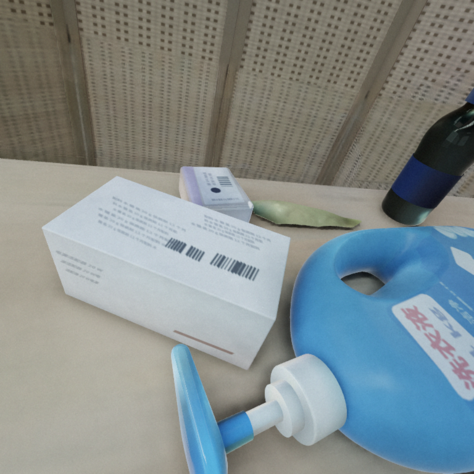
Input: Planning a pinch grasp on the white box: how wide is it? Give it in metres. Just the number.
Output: 0.081
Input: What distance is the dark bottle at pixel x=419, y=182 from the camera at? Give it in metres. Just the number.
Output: 0.293
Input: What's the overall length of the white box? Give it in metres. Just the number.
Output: 0.124
